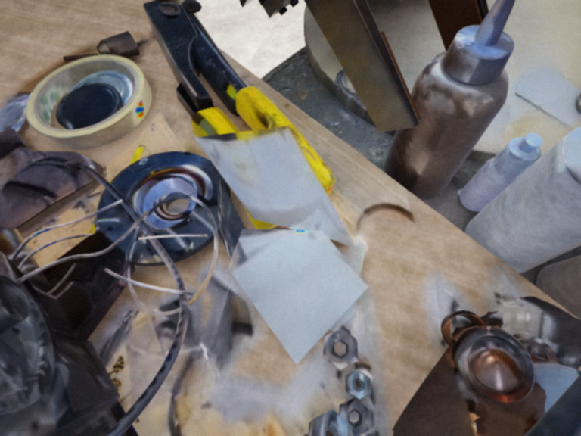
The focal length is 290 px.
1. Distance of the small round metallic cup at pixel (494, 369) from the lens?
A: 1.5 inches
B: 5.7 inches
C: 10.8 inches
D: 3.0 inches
B
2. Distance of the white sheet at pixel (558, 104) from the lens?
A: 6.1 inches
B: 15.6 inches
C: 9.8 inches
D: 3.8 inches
C
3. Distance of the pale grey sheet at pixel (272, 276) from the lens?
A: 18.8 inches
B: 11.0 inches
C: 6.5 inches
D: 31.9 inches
C
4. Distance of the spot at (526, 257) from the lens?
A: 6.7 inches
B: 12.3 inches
A
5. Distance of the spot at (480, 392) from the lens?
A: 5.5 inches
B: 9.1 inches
A
